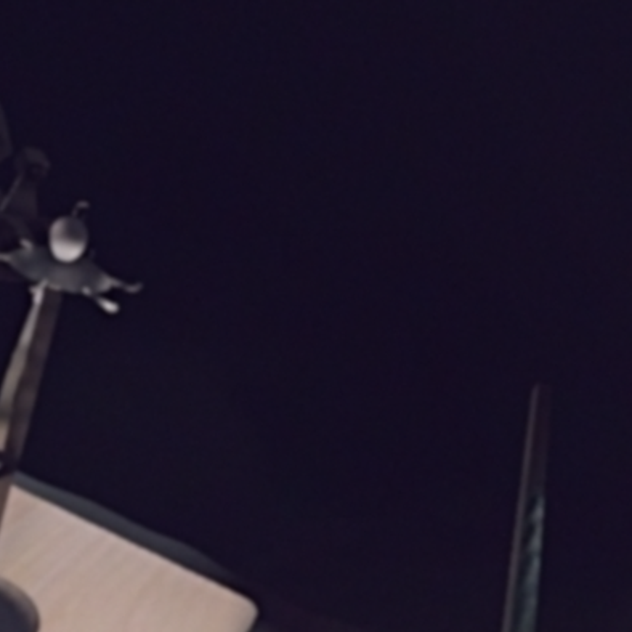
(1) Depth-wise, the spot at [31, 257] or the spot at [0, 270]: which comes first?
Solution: The spot at [31, 257]
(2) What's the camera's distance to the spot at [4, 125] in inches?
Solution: 55.7 inches
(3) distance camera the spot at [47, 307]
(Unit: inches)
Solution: 36.1 inches
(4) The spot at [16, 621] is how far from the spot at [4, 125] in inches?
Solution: 27.7 inches
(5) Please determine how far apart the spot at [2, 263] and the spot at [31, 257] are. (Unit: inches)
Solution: 9.6 inches
